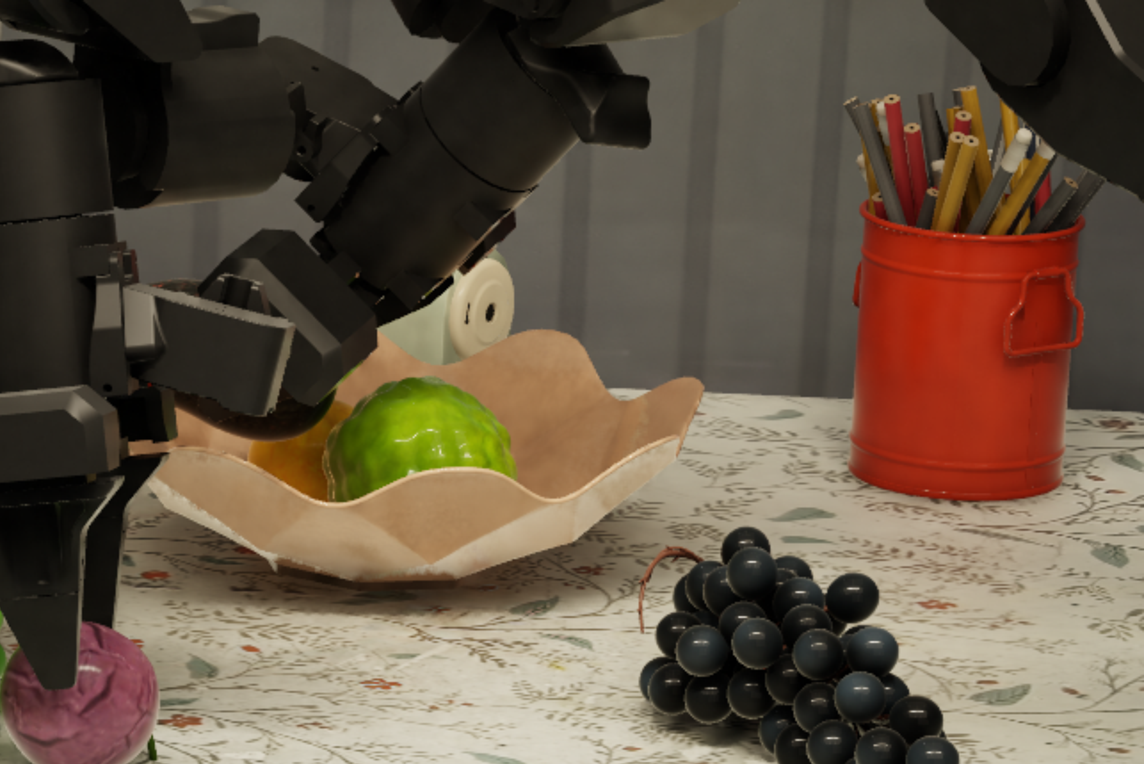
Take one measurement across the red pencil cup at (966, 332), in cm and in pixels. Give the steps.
True size ≈ 11.4 cm
Edge pixels: (955, 500), (973, 235)
Size in pixels = √((973 - 955)² + (500 - 235)²) = 266 px
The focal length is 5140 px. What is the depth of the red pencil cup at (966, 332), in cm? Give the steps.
Depth = focal length × true size / size in pixels = 5140 × 11.4 / 266 = 220.3 cm
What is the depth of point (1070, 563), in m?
2.088
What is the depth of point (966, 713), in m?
1.883
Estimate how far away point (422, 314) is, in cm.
219.5
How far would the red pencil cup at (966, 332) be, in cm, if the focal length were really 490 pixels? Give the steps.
Depth = focal length × true size / size in pixels = 490 × 11.4 / 266 = 21.0 cm
